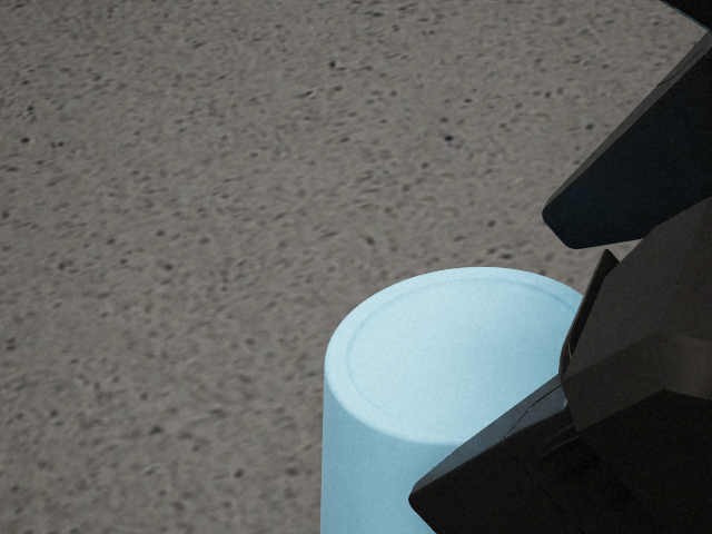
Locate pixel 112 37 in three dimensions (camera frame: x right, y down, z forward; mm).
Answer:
(-74, -70, 748)

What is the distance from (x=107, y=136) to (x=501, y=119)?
0.112 metres

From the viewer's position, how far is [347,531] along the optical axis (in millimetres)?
475

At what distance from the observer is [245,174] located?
0.678m

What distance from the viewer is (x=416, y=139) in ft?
2.242

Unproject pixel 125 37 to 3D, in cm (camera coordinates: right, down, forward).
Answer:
(-7.0, -7.0, 74.7)

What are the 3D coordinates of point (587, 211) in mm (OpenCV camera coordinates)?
(47, -11, 494)

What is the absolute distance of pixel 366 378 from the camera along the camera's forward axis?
1.535ft

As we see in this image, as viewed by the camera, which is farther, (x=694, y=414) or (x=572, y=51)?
(x=572, y=51)

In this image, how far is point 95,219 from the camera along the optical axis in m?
0.667

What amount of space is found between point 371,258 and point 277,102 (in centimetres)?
8.6

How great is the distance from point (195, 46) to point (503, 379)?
0.978ft

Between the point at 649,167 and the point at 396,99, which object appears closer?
the point at 649,167

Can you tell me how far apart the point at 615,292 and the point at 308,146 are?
0.332 metres

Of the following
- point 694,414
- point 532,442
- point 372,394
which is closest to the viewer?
point 694,414

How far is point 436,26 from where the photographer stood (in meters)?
0.734

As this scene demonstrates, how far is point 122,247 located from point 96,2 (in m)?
0.138

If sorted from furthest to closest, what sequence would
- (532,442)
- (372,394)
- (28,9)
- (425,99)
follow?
(28,9)
(425,99)
(372,394)
(532,442)

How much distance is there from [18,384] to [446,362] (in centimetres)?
17.3

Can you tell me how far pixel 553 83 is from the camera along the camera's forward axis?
70.0 cm

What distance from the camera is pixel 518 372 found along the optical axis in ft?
1.526

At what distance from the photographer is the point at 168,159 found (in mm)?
688
